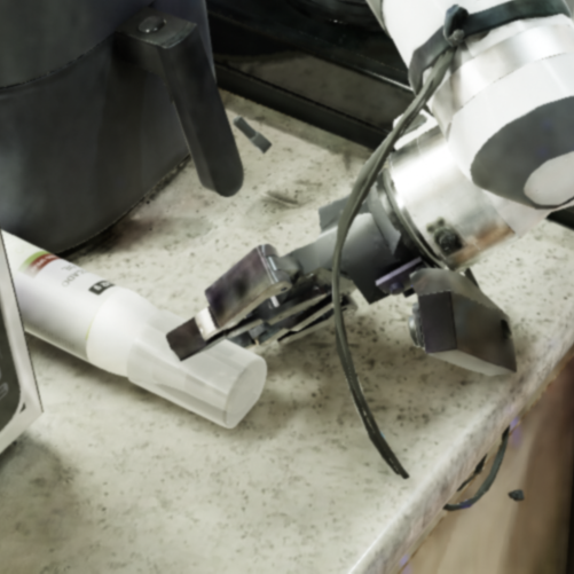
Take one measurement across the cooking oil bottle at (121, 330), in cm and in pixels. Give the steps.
True size ≈ 5.3 cm
Edge pixels: (102, 368), (139, 295)
Size in the image = √((139 - 102)² + (368 - 295)²) = 82 px
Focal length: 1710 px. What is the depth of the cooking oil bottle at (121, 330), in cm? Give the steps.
Depth = focal length × true size / size in the image = 1710 × 5.3 / 82 = 110.5 cm
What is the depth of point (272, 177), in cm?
128.7
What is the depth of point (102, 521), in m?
1.04
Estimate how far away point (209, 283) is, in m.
1.20
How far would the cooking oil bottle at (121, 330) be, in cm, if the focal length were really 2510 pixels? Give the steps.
Depth = focal length × true size / size in the image = 2510 × 5.3 / 82 = 162.2 cm
